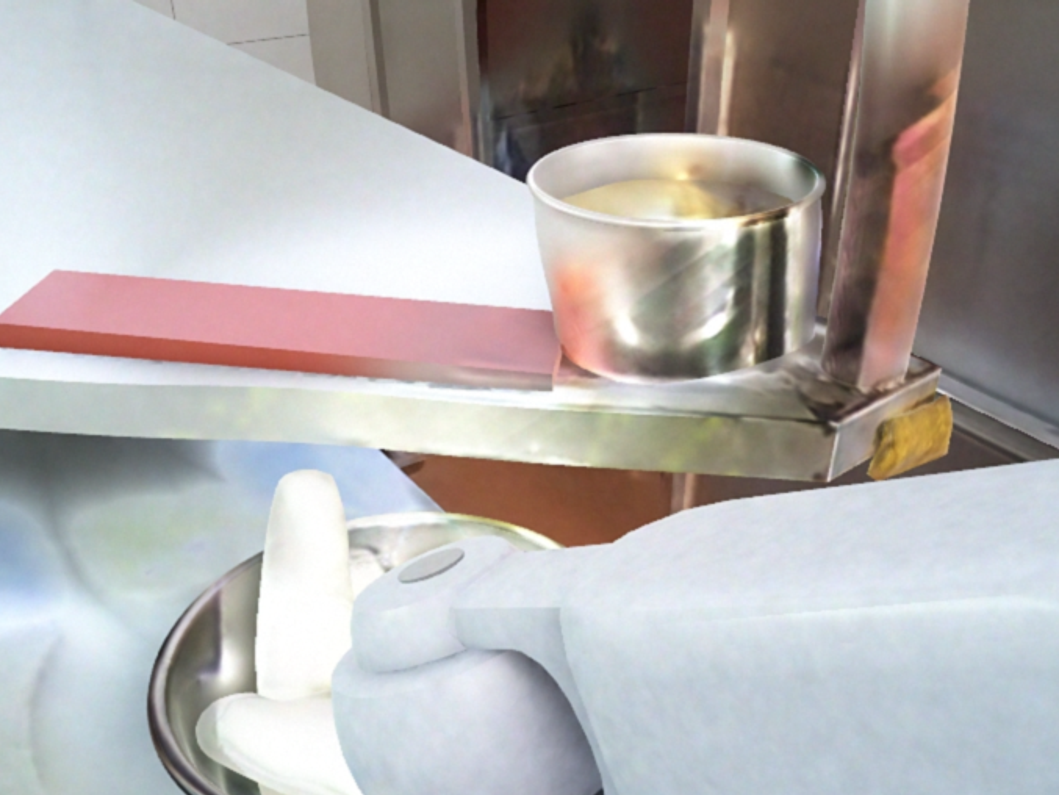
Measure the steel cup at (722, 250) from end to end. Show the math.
Real size ~ 12.1 cm
Edges: (544, 270), (821, 240)
Size in the image = sqrt((821 - 544)**2 + (270 - 240)**2) = 279 px
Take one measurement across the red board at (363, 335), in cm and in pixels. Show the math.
Real size ~ 26.1 cm
Edges: (7, 307), (561, 351)
Size in the image = sqrt((561 - 7)**2 + (351 - 307)**2) = 556 px
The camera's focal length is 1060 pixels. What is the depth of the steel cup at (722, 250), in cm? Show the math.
Depth = focal length * real size / size in the image = 1060 * 12.1 / 279 = 46.0 cm
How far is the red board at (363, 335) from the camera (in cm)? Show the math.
Depth = focal length * real size / size in the image = 1060 * 26.1 / 556 = 49.8 cm
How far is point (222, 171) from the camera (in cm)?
72.2
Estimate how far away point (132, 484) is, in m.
1.064
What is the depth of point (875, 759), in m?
0.213
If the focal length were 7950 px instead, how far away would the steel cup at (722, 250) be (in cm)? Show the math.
Depth = focal length * real size / size in the image = 7950 * 12.1 / 279 = 344.8 cm
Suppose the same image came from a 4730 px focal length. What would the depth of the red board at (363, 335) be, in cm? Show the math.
Depth = focal length * real size / size in the image = 4730 * 26.1 / 556 = 222.0 cm
